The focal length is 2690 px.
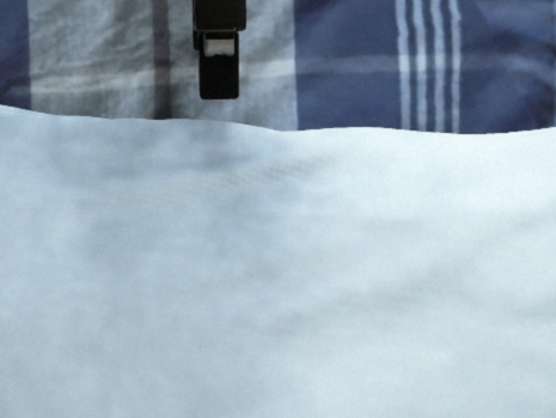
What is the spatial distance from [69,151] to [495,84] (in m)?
0.276

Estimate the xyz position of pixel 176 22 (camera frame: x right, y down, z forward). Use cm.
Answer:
(-6.0, -11.0, 158.1)

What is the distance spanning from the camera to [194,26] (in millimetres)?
1440

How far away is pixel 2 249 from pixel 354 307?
7.56 inches

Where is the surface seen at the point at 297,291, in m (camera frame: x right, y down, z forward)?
(0.010, 0.045, 1.454)

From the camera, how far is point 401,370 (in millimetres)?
1454

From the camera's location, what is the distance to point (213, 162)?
4.876 ft

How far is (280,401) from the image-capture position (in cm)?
143.5

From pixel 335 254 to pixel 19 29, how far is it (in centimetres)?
24.6

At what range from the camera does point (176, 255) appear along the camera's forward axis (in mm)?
1448

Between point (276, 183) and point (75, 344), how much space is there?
151mm

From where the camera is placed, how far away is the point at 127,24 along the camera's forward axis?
1581 mm

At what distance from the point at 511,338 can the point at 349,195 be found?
0.387 ft

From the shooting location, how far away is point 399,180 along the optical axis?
1.497 metres

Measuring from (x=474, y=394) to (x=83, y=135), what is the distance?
0.259 m

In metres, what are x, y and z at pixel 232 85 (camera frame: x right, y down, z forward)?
(-0.025, -0.067, 1.458)

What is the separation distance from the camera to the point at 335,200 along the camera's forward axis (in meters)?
1.480

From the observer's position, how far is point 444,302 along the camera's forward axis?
146.9 cm
